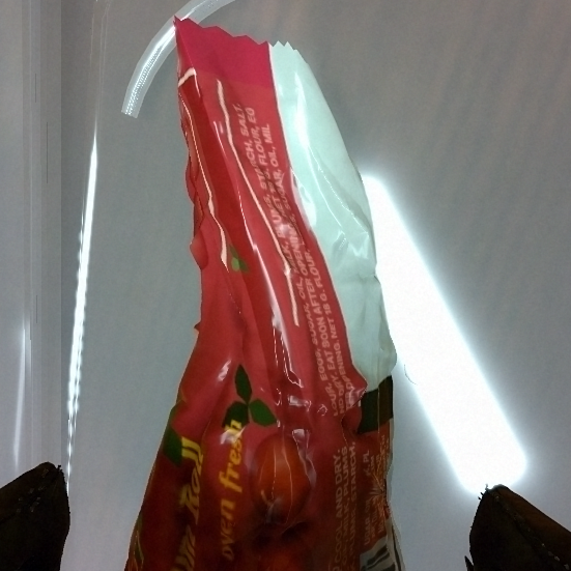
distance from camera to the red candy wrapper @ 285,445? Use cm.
9.0cm

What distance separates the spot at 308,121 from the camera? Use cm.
9.6cm

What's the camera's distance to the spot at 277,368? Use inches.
3.6in

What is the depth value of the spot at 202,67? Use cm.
9.3cm

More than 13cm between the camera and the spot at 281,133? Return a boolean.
False

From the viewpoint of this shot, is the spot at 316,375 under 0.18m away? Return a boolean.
True

